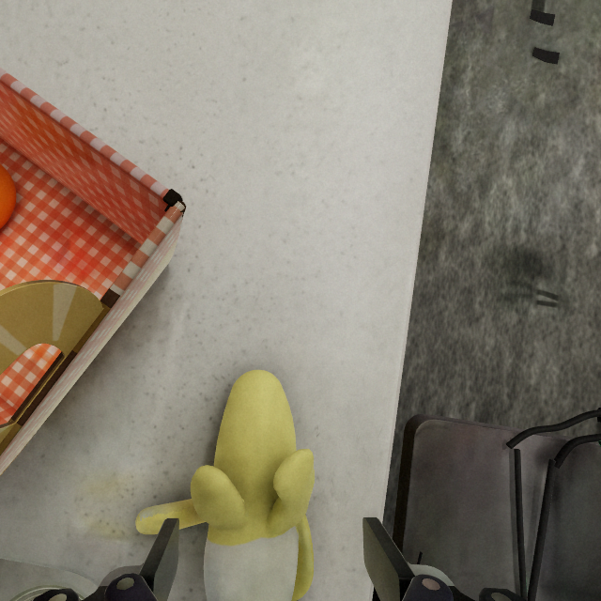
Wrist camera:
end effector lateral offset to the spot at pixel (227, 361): Left by 0.026 m
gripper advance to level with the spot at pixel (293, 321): 0.053 m
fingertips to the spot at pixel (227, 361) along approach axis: 0.052 m
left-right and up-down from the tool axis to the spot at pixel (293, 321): Right by 0.018 m, up by 0.102 m
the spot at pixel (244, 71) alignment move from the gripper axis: Left by 0.016 m, up by 0.285 m
